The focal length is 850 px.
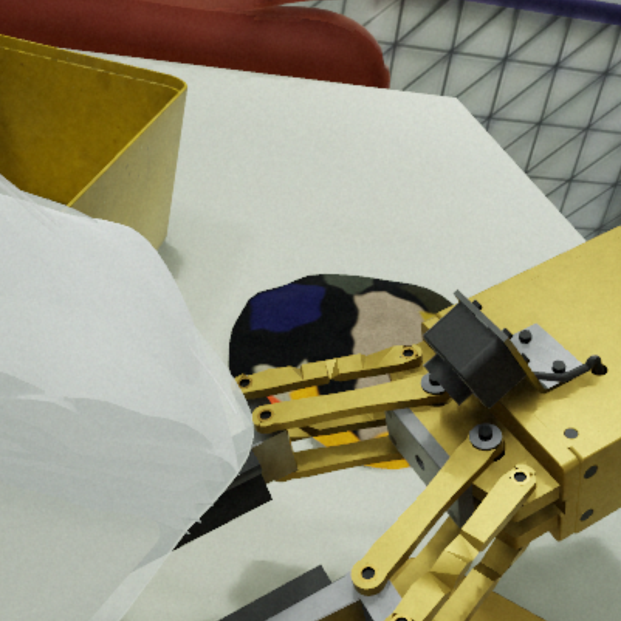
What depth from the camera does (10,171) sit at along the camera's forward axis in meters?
0.545

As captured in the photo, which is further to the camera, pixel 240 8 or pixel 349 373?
pixel 240 8

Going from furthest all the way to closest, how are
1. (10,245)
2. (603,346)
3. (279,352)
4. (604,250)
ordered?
(279,352), (604,250), (603,346), (10,245)

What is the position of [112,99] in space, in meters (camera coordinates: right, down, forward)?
(-0.116, -0.123, 0.512)

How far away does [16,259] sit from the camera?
187 mm

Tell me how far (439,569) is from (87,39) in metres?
0.772

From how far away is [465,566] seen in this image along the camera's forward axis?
0.232m

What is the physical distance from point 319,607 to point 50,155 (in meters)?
0.384

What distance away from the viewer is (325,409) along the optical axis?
0.936 ft

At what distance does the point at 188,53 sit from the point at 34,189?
1.307 feet

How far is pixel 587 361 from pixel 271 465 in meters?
0.113

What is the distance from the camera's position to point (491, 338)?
0.813ft

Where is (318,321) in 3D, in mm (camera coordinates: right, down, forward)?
(5, 6, 487)

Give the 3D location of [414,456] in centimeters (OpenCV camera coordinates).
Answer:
(3.5, 5.0, 28.4)

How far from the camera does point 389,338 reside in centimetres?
48.5

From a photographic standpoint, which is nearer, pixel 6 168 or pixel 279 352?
pixel 279 352

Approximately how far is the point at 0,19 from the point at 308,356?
1.929 ft

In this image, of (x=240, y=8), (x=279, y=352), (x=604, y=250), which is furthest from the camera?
(x=240, y=8)

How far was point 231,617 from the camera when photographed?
23.9 centimetres

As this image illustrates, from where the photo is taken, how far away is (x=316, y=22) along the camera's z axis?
35.71 inches

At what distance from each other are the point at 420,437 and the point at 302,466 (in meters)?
0.050

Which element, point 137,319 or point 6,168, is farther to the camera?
point 6,168

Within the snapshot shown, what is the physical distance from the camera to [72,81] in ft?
1.676
